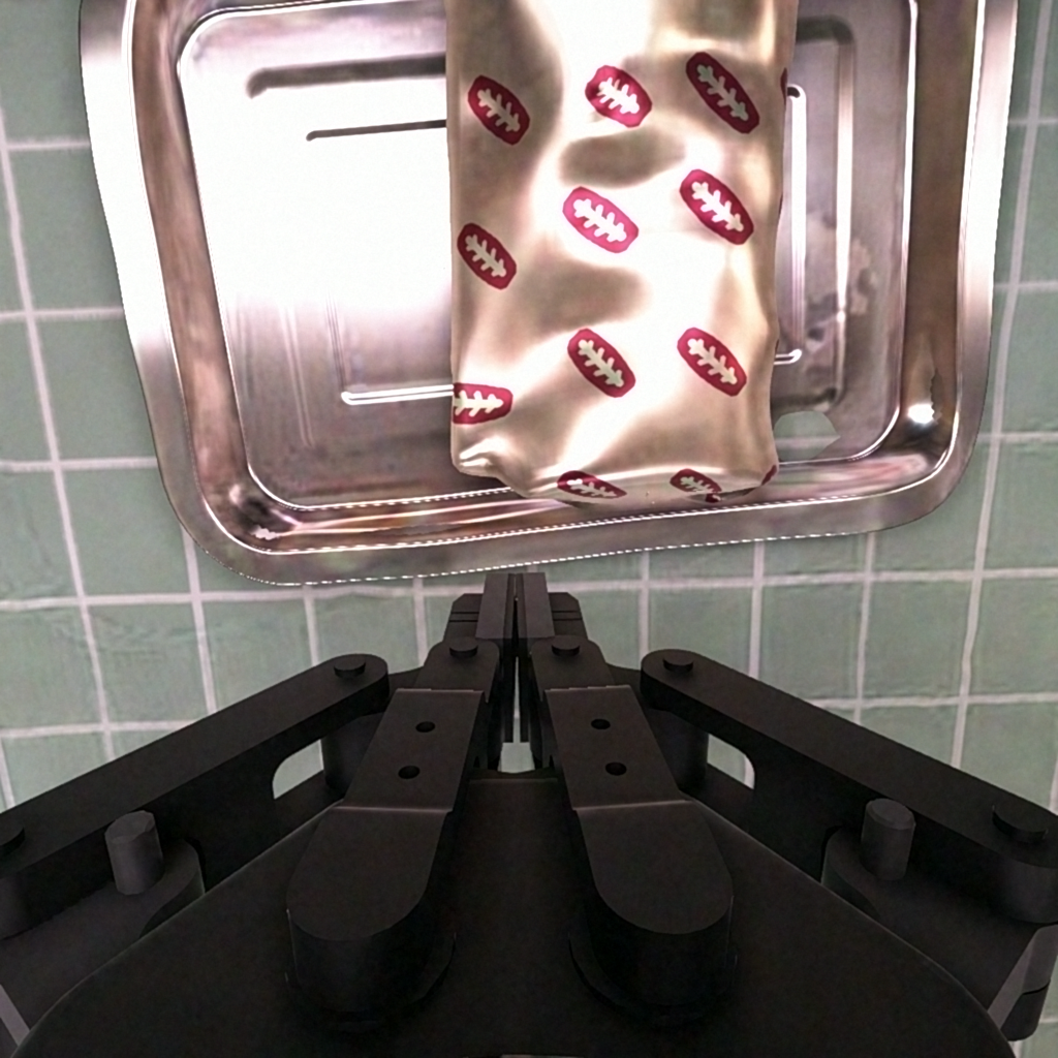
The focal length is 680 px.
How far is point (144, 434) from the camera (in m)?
0.221
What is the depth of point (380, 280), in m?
0.211
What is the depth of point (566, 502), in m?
0.221
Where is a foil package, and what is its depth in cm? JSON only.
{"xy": [634, 138], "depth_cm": 16.9}
